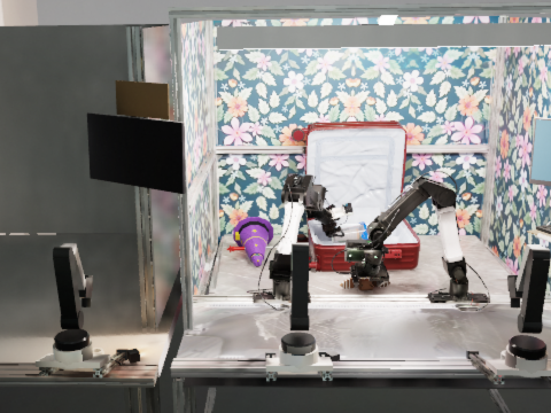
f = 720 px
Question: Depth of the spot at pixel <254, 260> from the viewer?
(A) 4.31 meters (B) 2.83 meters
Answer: B

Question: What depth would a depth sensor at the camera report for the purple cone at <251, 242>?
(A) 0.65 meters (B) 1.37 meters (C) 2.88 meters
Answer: C

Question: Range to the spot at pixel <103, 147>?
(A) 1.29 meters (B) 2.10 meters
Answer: B

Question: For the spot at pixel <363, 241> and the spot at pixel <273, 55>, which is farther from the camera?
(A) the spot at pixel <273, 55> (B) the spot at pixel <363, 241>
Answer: A

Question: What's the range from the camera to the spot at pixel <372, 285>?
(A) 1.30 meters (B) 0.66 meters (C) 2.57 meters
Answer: C

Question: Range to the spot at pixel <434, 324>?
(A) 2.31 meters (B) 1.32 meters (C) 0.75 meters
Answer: A

